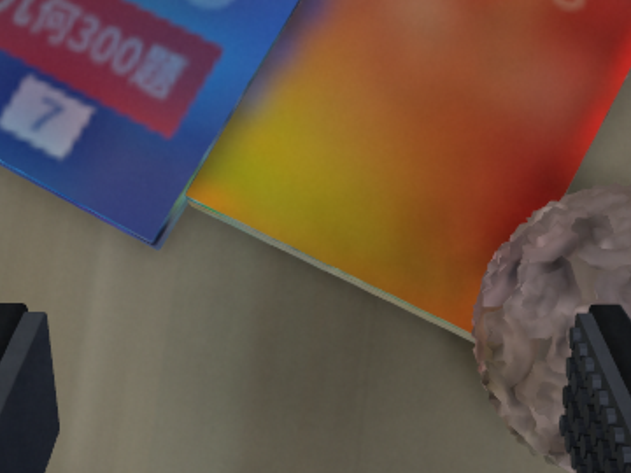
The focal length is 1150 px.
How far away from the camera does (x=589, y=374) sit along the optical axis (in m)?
0.148

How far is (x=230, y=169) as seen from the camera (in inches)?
22.27

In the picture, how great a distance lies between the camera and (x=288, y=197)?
562 mm

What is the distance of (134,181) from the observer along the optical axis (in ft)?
1.848

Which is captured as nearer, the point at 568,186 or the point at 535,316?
the point at 535,316

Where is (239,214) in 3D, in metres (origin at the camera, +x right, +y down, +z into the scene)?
(-0.037, -0.011, 0.561)

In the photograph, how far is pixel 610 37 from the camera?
0.574 meters

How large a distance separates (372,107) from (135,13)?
5.06 inches

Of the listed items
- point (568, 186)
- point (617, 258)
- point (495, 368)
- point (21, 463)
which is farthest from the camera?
point (568, 186)

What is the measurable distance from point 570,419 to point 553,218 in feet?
0.917

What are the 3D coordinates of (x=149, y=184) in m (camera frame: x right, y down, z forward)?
(-0.081, -0.025, 0.563)

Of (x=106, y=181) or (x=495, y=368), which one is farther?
(x=106, y=181)

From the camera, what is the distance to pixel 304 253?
55.7 centimetres

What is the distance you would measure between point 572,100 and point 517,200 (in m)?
0.058

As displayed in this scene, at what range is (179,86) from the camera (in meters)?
0.572

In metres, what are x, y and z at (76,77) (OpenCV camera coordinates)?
(-0.119, -0.079, 0.575)

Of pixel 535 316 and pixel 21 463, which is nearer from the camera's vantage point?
pixel 21 463

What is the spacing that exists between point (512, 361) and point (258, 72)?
223 mm

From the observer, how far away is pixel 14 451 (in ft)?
0.469

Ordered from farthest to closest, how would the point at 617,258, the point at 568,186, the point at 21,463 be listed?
the point at 568,186 > the point at 617,258 > the point at 21,463

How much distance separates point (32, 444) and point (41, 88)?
1.460 feet

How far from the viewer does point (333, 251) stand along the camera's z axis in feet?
1.825

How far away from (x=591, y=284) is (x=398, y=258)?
5.91 inches
